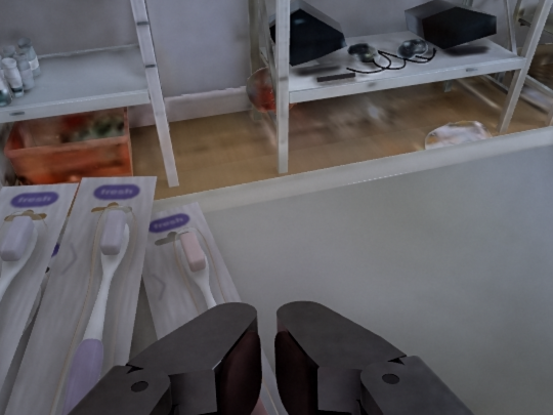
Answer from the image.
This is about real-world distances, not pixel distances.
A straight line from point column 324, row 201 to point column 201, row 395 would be 0.180 metres long.
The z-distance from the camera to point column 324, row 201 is 0.304 metres.
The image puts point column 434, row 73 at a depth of 1.849 metres.
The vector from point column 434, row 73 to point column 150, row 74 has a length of 1.157 metres.
